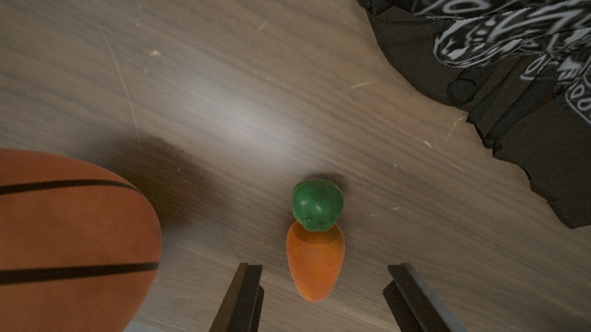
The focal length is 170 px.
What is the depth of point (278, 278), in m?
0.157
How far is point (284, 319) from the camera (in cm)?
17.2
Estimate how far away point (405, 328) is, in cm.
7.7
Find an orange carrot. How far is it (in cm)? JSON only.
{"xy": [315, 267], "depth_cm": 10.2}
